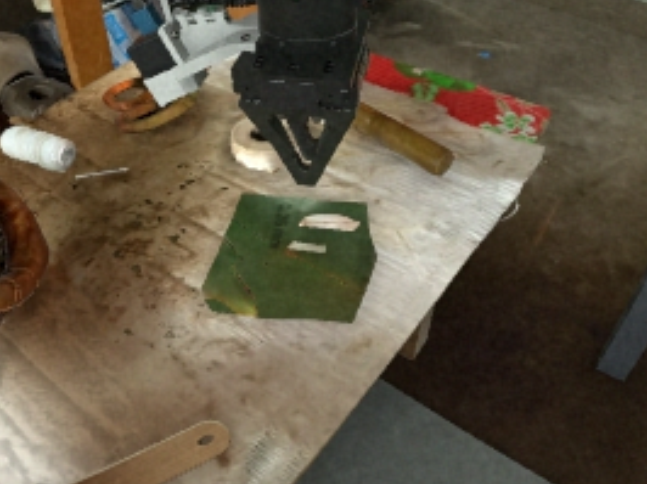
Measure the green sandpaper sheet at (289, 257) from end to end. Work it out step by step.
Actual span ≈ 10.5 cm
Endpoints: (219, 252), (374, 265)
Span in pixels = √((374 − 219)² + (265 − 252)²) = 156 px
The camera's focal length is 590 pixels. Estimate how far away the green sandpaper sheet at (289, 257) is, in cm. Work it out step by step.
Distance = focal length × actual span / span in pixels = 590 × 10.5 / 156 = 39.7 cm
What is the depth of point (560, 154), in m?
1.053
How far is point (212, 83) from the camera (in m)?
0.578
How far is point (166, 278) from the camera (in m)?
0.382
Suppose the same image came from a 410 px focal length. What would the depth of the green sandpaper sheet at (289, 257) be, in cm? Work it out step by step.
Distance = focal length × actual span / span in pixels = 410 × 10.5 / 156 = 27.6 cm
